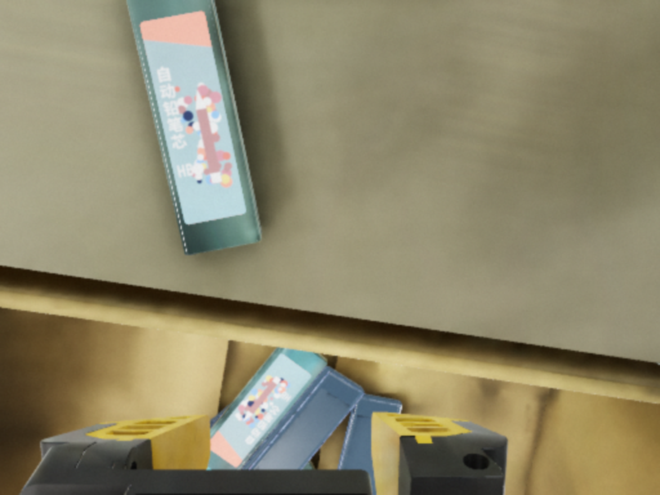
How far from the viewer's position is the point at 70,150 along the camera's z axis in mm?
257

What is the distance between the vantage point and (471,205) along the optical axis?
0.271m

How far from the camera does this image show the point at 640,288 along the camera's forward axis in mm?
281

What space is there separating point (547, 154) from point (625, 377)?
0.357ft

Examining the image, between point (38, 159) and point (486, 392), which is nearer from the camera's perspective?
point (38, 159)

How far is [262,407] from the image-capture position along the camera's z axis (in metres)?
0.396

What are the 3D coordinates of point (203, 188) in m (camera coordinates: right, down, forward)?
(-0.049, -0.023, 0.246)

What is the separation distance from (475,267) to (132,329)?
228 mm

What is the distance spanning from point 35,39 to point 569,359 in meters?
0.270

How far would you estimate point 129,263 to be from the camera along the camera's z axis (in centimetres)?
26.6

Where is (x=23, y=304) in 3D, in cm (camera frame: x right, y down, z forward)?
(-12.7, 2.4, 26.5)

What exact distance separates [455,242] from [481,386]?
0.180 meters

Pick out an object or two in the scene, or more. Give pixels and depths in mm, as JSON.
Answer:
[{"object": "dark blue case", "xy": [316, 401], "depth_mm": 391}]

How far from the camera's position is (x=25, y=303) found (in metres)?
0.265

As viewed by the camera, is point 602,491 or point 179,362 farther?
point 179,362

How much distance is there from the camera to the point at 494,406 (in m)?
0.423

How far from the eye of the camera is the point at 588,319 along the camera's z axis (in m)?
0.282

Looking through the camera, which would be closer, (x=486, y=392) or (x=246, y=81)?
(x=246, y=81)
